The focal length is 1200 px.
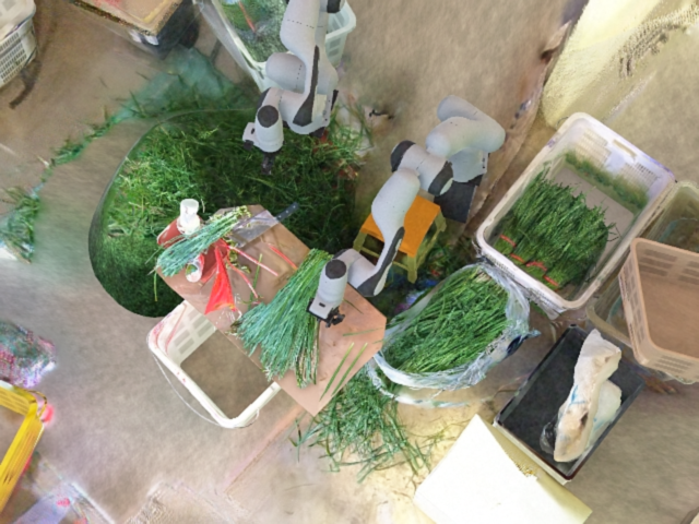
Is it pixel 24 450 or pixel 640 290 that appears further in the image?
pixel 24 450

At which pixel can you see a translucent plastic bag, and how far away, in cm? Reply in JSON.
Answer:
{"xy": [507, 346], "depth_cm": 435.8}

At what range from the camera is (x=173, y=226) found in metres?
4.230

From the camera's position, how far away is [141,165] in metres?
4.455

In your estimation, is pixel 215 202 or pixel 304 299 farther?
pixel 215 202

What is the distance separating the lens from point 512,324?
4352mm

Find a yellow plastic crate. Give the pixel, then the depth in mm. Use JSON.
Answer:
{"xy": [12, 468], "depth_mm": 4229}

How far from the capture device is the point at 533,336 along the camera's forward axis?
4358mm

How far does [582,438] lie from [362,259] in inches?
38.55

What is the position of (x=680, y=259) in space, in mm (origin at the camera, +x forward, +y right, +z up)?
(3963, 1094, 9)

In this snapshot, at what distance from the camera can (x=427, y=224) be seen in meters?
4.483

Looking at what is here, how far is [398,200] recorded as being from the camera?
148.95 inches

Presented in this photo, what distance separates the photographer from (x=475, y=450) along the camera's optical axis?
4104 mm

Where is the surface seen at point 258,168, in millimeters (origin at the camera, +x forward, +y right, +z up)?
(4747, -361, 369)

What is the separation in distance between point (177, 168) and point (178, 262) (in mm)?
499

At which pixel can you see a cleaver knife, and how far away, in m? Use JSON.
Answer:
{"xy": [260, 222], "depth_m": 4.329}

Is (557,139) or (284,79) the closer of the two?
(284,79)

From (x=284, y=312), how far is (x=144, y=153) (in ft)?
2.951

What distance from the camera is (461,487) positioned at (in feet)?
13.337

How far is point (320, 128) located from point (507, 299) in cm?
93.5
